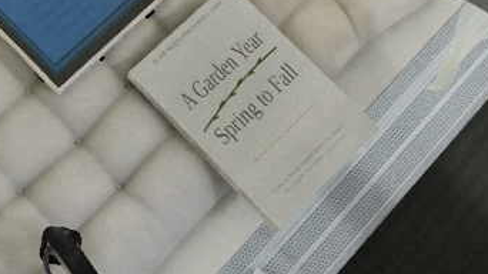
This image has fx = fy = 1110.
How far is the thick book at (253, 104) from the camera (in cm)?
105.8
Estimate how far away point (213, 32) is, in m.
1.081
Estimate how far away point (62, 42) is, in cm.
104.3
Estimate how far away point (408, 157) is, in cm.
137.9
